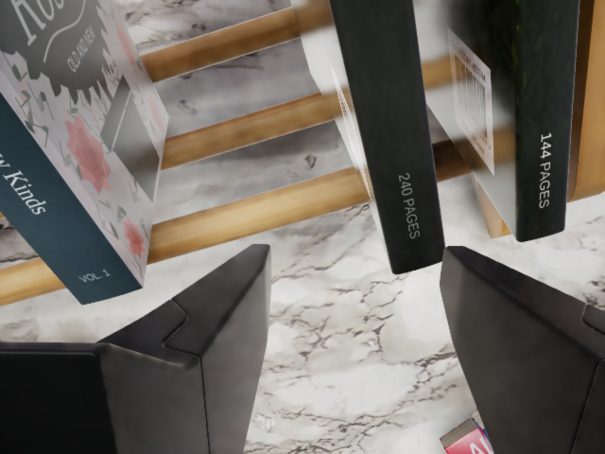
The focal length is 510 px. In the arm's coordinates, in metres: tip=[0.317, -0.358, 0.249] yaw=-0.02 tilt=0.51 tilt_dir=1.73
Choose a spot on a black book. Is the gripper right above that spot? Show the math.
Black book: at (378, 96)
Spot straight below the gripper: (355, 267)
Error right in the picture ≈ 0.005 m
Error up in the picture ≈ 0.037 m
Picture right, in the arm's axes = (cos(yaw), sin(yaw)) = (cos(-0.02), sin(-0.02)) = (1.000, -0.020)
Picture up, in the arm's axes = (-sin(yaw), cos(yaw)) = (0.020, 1.000)
Move = error right × picture right + error up × picture up = 0.005 × (1.000, -0.020) + 0.037 × (0.020, 1.000) = (0.006, 0.037) m
Goal = tip + move = (0.317, -0.358) + (0.006, 0.037) = (0.323, -0.321) m
Length of the move = √(0.006² + 0.037²) = 0.037 m
Lined up (within 0.02 m)? 0.037 ≥ 0.02, so no
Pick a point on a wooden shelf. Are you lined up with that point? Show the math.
Wooden shelf: at (221, 231)
Spot straight below the gripper: (355, 267)
Error right in the picture ≈ -0.050 m
Error up in the picture ≈ 0.014 m
Picture right, in the arm's axes = (cos(yaw), sin(yaw)) = (cos(-0.02), sin(-0.02)) = (1.000, -0.020)
Picture up, in the arm's axes = (-sin(yaw), cos(yaw)) = (0.020, 1.000)
Move = error right × picture right + error up × picture up = -0.050 × (1.000, -0.020) + 0.014 × (0.020, 1.000) = (-0.050, 0.015) m
Goal = tip + move = (0.317, -0.358) + (-0.050, 0.015) = (0.267, -0.343) m
Length of the move = √((-0.050)² + 0.015²) = 0.052 m
Lined up (within 0.02 m)? 0.052 ≥ 0.02, so no
